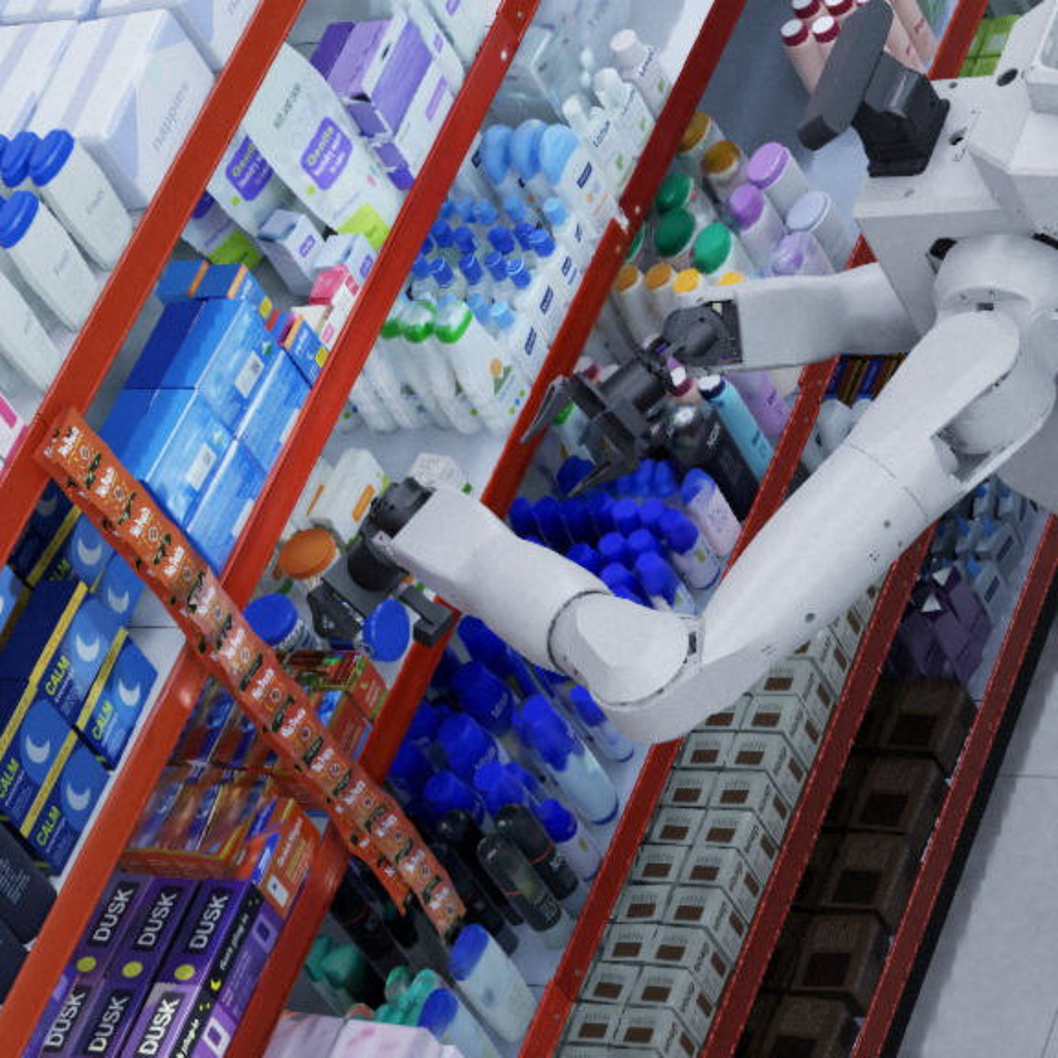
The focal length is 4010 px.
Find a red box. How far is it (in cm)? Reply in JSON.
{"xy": [285, 851], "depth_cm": 421.9}
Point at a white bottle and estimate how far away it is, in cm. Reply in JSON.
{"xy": [526, 300], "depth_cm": 460.7}
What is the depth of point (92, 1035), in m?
4.135
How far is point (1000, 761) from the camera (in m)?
5.367
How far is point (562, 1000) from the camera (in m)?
4.451
